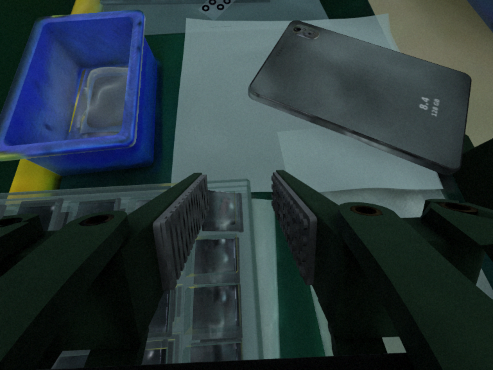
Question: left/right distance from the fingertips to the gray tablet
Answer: 5.5 inches to the right

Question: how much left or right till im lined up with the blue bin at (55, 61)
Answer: 7.0 inches to the left

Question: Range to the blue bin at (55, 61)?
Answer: 7.7 inches

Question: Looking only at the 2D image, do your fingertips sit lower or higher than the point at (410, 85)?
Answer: lower

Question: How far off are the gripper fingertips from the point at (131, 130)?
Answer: 3.7 inches

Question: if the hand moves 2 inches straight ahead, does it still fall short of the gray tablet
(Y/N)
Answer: Y

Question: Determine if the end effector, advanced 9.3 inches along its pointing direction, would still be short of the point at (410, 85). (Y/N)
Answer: N

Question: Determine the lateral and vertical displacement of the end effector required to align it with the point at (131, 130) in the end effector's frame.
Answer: 3.1 inches to the left, 1.4 inches up

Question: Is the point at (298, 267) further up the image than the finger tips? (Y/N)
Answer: N

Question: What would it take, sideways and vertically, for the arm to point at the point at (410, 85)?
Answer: 6.9 inches to the right, 3.2 inches up

